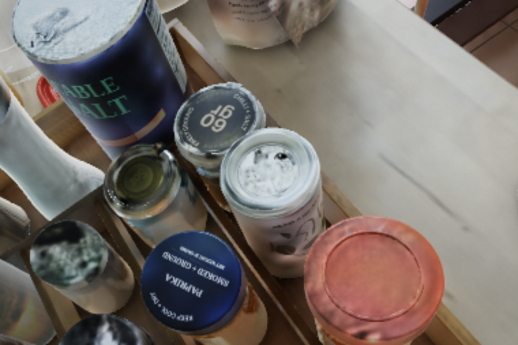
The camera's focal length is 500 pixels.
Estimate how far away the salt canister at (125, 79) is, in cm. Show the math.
Physical span ~ 7.9 cm
Edges: (73, 112), (175, 48)
Span in the image = sqrt((175 - 73)**2 + (112 - 48)**2) = 120 px
Distance = focal length * physical span / span in the image = 500 * 7.9 / 120 = 32.9 cm
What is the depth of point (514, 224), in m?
0.321
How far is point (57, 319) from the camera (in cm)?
32.5
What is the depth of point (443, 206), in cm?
33.7
